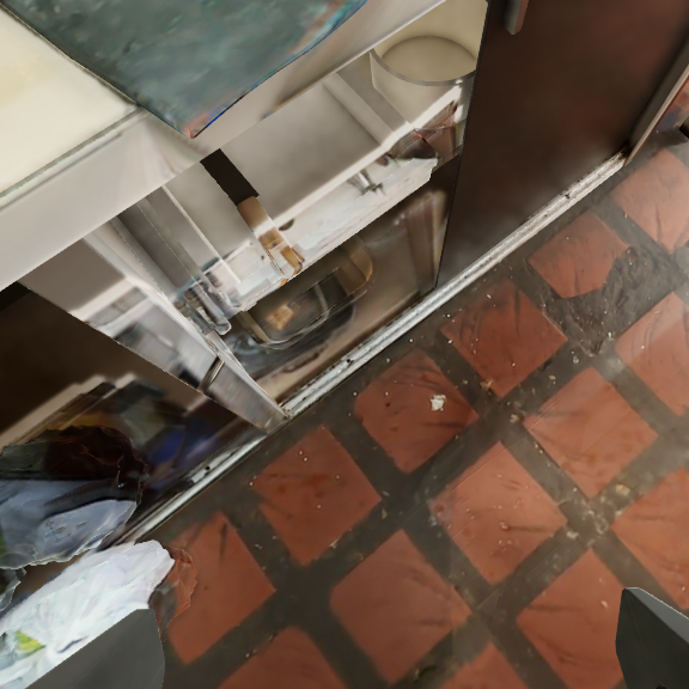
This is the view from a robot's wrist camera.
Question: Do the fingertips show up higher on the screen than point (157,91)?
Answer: No.

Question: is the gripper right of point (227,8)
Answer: yes

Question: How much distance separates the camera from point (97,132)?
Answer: The camera depth at point (97,132) is 0.242 m.

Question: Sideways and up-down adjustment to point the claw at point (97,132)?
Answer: Pointing the fingers straight at point (97,132) calls for a shift of 0.120 m left and 0.085 m up.

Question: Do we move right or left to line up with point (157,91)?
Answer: With respect to the fingers, point (157,91) is located on the left.

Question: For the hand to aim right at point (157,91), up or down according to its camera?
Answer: Aiming the end effector at point (157,91) requires, in the camera image, a move up.

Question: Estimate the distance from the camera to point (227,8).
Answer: The camera depth at point (227,8) is 0.254 m.

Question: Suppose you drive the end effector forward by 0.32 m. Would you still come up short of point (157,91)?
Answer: no

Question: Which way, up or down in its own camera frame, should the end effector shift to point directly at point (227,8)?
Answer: In this camera frame, the fingers aim at point (227,8) once they move up.

